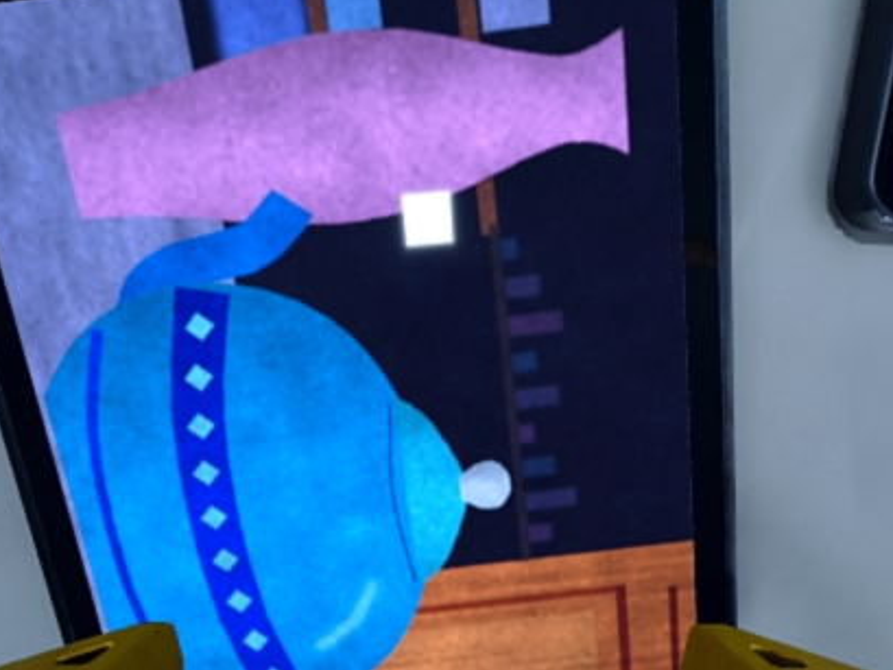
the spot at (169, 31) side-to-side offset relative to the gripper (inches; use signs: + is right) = -2.1
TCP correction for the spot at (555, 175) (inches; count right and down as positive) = [+1.0, -3.2]
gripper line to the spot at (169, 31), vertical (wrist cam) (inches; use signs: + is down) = -4.3
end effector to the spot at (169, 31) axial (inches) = 2.0
